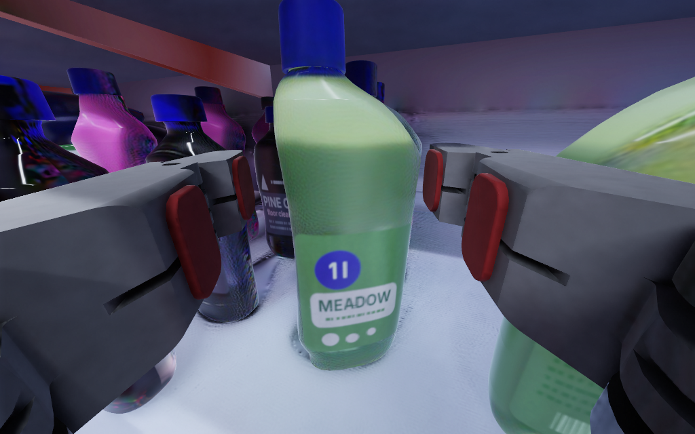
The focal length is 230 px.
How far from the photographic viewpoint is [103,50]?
410mm

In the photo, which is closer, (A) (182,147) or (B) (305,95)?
(B) (305,95)

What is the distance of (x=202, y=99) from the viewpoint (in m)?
0.299

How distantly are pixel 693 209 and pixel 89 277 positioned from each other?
94 millimetres

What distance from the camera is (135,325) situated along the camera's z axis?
4.8 centimetres

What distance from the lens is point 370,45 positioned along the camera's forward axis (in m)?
0.389

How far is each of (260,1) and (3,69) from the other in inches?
30.68

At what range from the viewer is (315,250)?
13.6 centimetres

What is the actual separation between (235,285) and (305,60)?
7.17 inches

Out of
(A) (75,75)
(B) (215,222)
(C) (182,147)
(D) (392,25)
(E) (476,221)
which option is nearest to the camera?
(E) (476,221)

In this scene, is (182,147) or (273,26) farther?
(273,26)

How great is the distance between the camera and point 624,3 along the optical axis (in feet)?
0.839

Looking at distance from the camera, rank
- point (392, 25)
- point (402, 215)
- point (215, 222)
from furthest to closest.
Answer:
point (392, 25)
point (402, 215)
point (215, 222)

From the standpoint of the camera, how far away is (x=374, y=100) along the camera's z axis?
0.381 feet

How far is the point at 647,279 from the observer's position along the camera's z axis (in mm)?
37

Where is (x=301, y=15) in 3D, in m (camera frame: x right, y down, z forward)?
(-0.019, -0.085, 0.098)

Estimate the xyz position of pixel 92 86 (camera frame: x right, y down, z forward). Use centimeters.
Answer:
(-22.3, -11.4, 20.4)

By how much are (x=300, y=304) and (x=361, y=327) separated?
46mm

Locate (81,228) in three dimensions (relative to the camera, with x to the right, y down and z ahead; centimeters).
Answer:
(-4.4, 0.2, 3.9)

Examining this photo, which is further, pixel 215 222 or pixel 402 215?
pixel 402 215

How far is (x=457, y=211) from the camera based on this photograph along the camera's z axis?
0.111m

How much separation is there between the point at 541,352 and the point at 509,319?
3.10 inches

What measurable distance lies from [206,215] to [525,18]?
424mm
